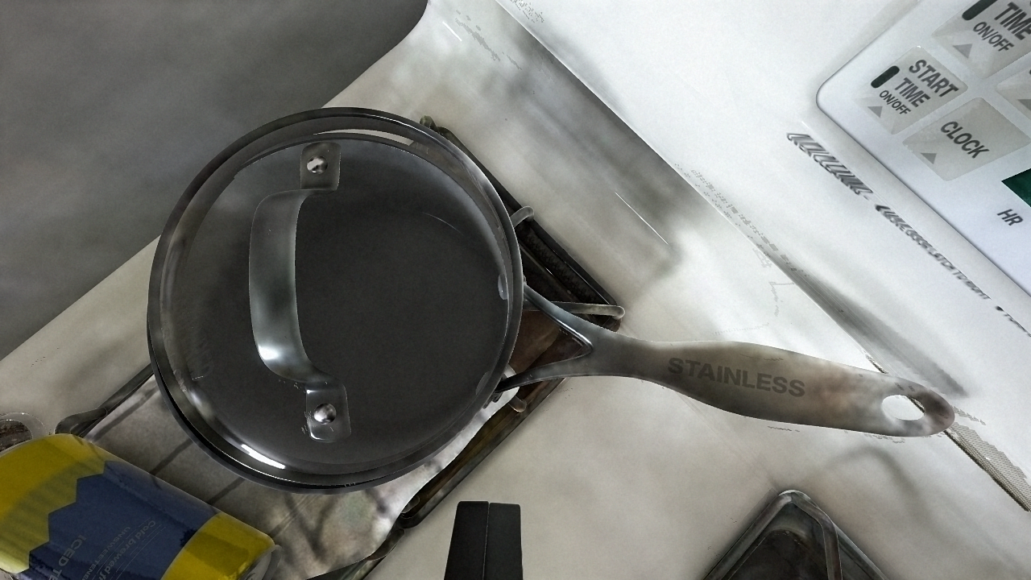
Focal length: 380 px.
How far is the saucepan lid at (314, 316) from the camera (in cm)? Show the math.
Physical size ≈ 16.6 cm
Opposite edges: (199, 432), (471, 160)
Apparent size = √((471 - 199)² + (432 - 160)²) = 385 px
Distance from the camera = focal length · physical size / apparent size = 380 · 16.6 / 385 = 16.4 cm
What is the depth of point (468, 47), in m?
0.31
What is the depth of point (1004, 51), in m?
0.09
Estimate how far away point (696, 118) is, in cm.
15.0
